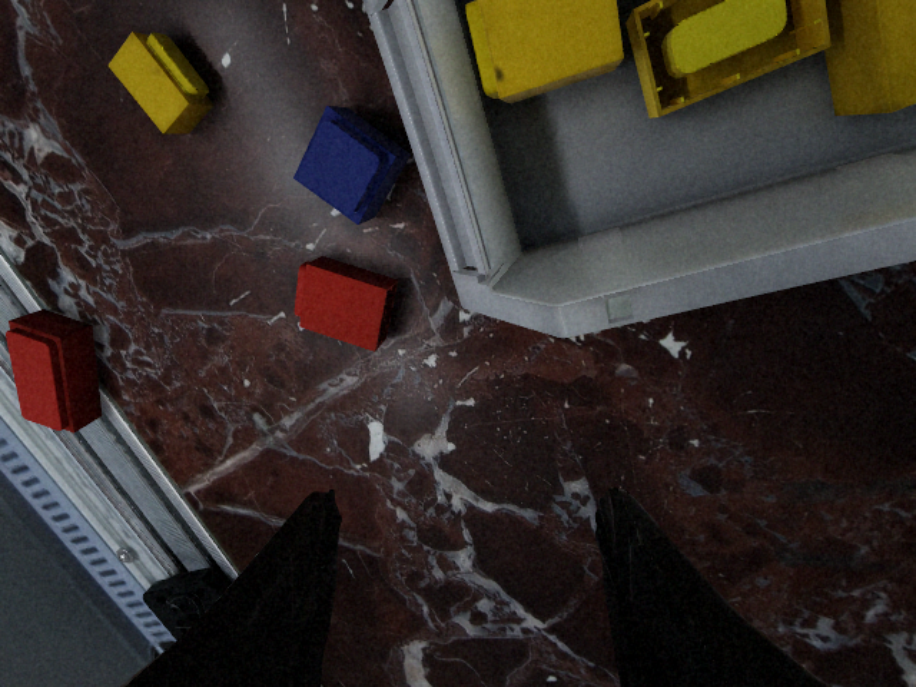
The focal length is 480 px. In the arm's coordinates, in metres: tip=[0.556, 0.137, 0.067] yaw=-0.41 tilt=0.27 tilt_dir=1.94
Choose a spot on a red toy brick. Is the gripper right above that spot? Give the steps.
Red toy brick: pixel (358, 318)
Spot straight below the gripper: (521, 310)
Offset right in the picture ≈ -0.072 m
Offset up in the picture ≈ -0.002 m
Picture right, in the arm's axes = (cos(yaw), sin(yaw)) = (cos(-0.41), sin(-0.41)) = (0.917, -0.399)
Picture up, in the arm's axes = (-sin(yaw), cos(yaw)) = (0.399, 0.917)
Move = offset right · picture right + offset up · picture up = -0.072 · (0.917, -0.399) + (-0.002) · (0.399, 0.917) = (-0.067, 0.027) m
Goal = tip + move = (0.556, 0.137) + (-0.067, 0.027) = (0.489, 0.164) m
Length of the move = √((-0.067)² + 0.027²) = 0.072 m
Lined up (within 0.02 m)? 0.072 ≥ 0.02, so no
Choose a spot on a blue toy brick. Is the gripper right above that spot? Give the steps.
Blue toy brick: pixel (331, 171)
Spot straight below the gripper: (521, 310)
Offset right in the picture ≈ -0.072 m
Offset up in the picture ≈ 0.061 m
Picture right, in the arm's axes = (cos(yaw), sin(yaw)) = (cos(-0.41), sin(-0.41)) = (0.917, -0.399)
Picture up, in the arm's axes = (-sin(yaw), cos(yaw)) = (0.399, 0.917)
Move = offset right · picture right + offset up · picture up = -0.072 · (0.917, -0.399) + 0.061 · (0.399, 0.917) = (-0.042, 0.085) m
Goal = tip + move = (0.556, 0.137) + (-0.042, 0.085) = (0.514, 0.222) m
Length of the move = √((-0.042)² + 0.085²) = 0.095 m
Lined up (within 0.02 m)? 0.095 ≥ 0.02, so no
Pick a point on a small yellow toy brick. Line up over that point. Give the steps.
Small yellow toy brick: pixel (162, 72)
Spot straight below the gripper: (521, 310)
Offset right in the picture ≈ -0.143 m
Offset up in the picture ≈ 0.099 m
Picture right, in the arm's axes = (cos(yaw), sin(yaw)) = (cos(-0.41), sin(-0.41)) = (0.917, -0.399)
Picture up, in the arm's axes = (-sin(yaw), cos(yaw)) = (0.399, 0.917)
Move = offset right · picture right + offset up · picture up = -0.143 · (0.917, -0.399) + 0.099 · (0.399, 0.917) = (-0.092, 0.148) m
Goal = tip + move = (0.556, 0.137) + (-0.092, 0.148) = (0.464, 0.285) m
Length of the move = √((-0.092)² + 0.148²) = 0.174 m
Lined up to begin with (within 0.02 m)? 0.174 ≥ 0.02, so no
